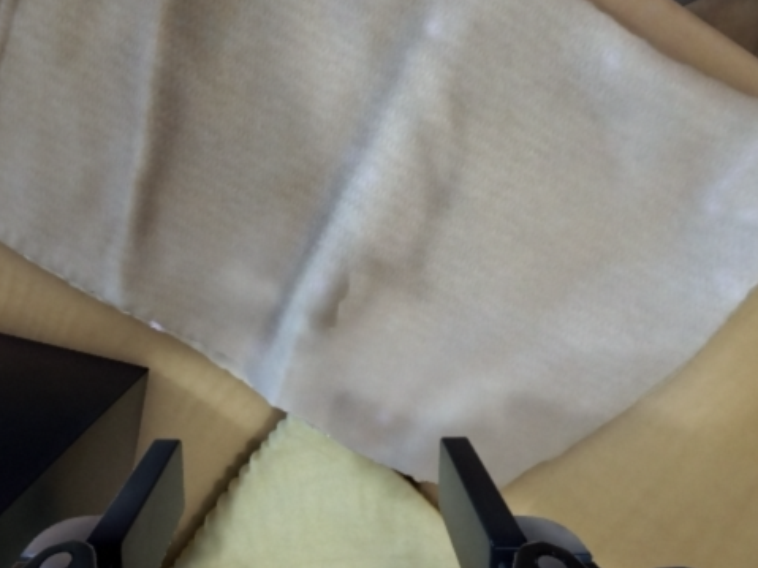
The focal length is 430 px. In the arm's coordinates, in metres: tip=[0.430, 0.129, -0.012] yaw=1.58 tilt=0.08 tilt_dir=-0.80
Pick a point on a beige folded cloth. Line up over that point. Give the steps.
Beige folded cloth: pixel (155, 32)
Spot straight below the gripper: (325, 355)
Offset right in the picture ≈ -0.069 m
Offset up in the picture ≈ 0.138 m
Picture right, in the arm's axes = (cos(yaw), sin(yaw)) = (cos(1.58), sin(1.58)) = (-0.009, 1.000)
Picture up, in the arm's axes = (-sin(yaw), cos(yaw)) = (-1.000, -0.009)
Move = offset right × picture right + offset up × picture up = -0.069 × (-0.009, 1.000) + 0.138 × (-1.000, -0.009) = (-0.137, -0.070) m
Goal = tip + move = (0.430, 0.129) + (-0.137, -0.070) = (0.293, 0.059) m
Distance to move = √((-0.137)² + (-0.070)²) = 0.154 m
Lined up before the move (within 0.02 m)? 0.154 ≥ 0.02, so no
